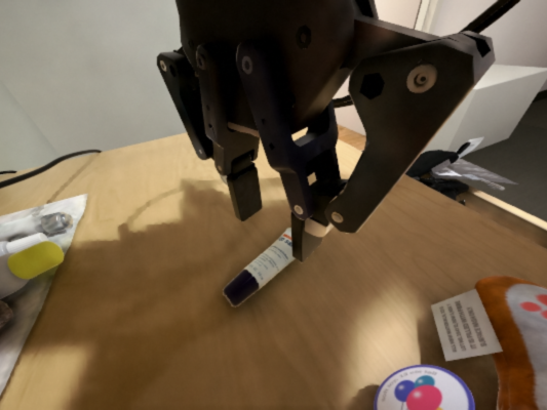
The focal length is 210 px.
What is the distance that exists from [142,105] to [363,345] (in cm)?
122.8

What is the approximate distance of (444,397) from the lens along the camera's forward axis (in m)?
0.079

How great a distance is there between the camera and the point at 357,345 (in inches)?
5.11

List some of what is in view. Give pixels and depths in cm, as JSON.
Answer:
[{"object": "white tube", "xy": [268, 261], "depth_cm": 16.0}]

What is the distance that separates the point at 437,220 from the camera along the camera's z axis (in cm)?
20.2

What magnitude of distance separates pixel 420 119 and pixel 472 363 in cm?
15.0

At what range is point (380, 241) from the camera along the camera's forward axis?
7.43 inches

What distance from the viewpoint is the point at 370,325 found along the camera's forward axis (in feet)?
0.453

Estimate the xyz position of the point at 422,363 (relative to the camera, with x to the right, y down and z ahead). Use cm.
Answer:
(8.3, 8.9, 12.2)

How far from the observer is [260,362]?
12.6cm

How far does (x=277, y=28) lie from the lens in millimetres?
61

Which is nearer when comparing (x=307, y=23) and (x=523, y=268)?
(x=307, y=23)

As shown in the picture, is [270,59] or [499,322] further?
[499,322]

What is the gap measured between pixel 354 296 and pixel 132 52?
47.28 inches

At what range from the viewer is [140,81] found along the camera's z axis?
3.071 ft

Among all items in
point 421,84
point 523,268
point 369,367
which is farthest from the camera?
point 523,268

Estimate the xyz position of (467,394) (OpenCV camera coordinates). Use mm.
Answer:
(68, 66, 76)

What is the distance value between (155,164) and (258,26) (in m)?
0.334
